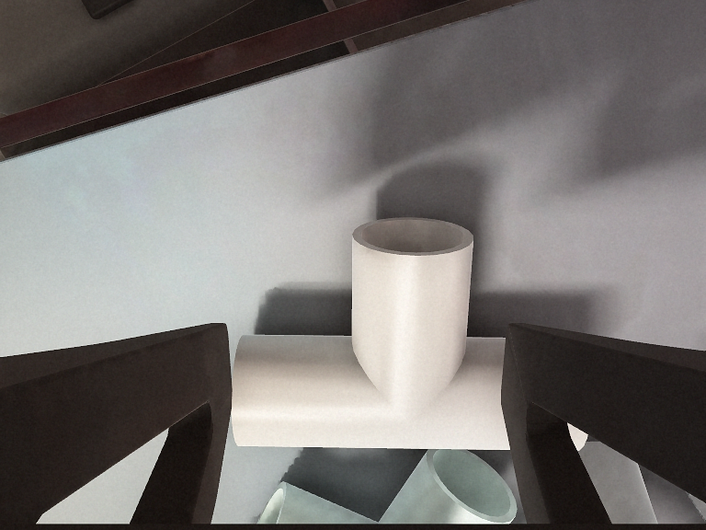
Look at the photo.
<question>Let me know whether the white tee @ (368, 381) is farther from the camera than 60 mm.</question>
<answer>yes</answer>
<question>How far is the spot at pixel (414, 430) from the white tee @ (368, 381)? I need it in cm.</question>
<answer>1.4 cm</answer>
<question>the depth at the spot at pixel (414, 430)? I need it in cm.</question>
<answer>13.4 cm</answer>
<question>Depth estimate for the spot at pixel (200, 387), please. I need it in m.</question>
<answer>0.085 m</answer>
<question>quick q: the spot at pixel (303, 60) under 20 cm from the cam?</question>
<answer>no</answer>
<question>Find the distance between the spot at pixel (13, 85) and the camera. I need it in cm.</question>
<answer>55.0 cm</answer>
